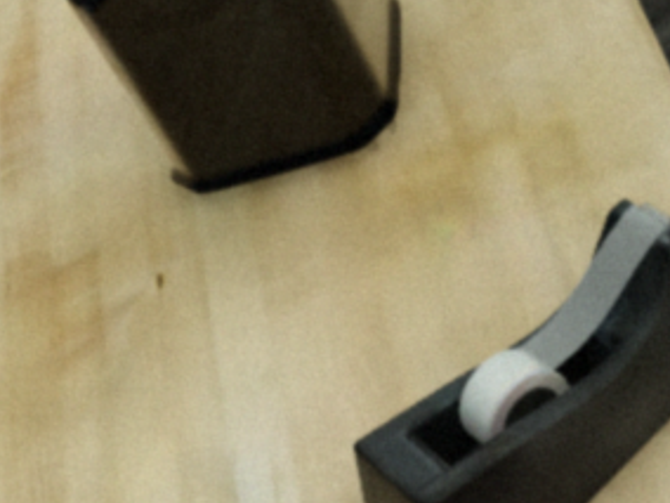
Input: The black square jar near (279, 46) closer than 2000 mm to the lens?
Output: Yes
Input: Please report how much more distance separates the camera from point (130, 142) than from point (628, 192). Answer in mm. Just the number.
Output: 164
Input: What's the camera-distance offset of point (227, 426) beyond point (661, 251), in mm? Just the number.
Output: 120
